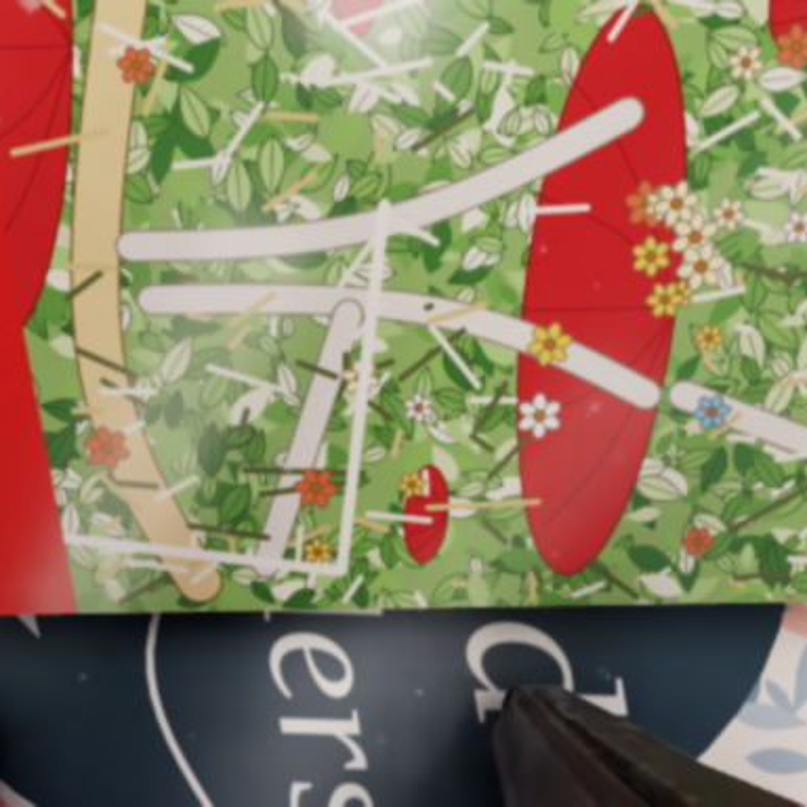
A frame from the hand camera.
How far laterally do the gripper fingers have to travel to be aligned with the point at <410, 677>? 22 millimetres right
Measure how far the point at <234, 3> is from the gripper's fingertips. 80 millimetres
